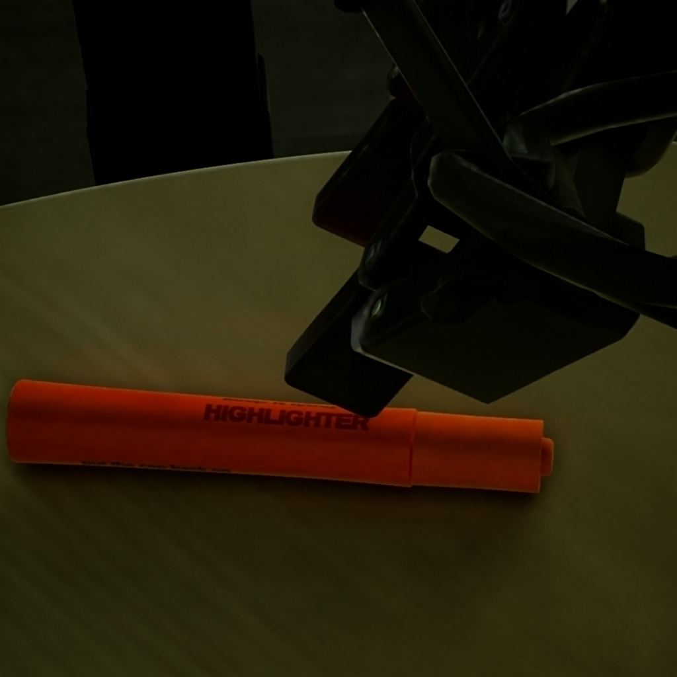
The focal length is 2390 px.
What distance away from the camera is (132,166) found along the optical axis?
3.180 ft

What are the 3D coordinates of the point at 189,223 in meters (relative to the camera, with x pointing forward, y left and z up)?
(0.577, 0.036, 0.028)

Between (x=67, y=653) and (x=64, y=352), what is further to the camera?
(x=64, y=352)

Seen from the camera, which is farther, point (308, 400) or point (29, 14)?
point (29, 14)

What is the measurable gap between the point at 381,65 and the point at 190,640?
124.1cm

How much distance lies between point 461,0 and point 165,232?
0.149m

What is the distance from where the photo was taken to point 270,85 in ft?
5.582

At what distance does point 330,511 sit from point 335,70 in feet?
3.980

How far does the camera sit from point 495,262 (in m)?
0.267

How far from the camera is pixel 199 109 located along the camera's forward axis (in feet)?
3.126

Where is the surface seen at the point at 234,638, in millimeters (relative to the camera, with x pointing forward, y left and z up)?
(497, 22, -62)

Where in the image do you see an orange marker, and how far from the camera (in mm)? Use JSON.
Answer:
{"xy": [119, 420], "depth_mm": 515}

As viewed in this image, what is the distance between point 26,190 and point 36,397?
1140 mm

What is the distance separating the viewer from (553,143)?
0.295 meters

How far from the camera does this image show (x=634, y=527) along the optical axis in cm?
51.0

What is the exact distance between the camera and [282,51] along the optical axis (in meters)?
1.725

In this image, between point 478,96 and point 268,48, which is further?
point 268,48

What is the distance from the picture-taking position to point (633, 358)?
1.778ft
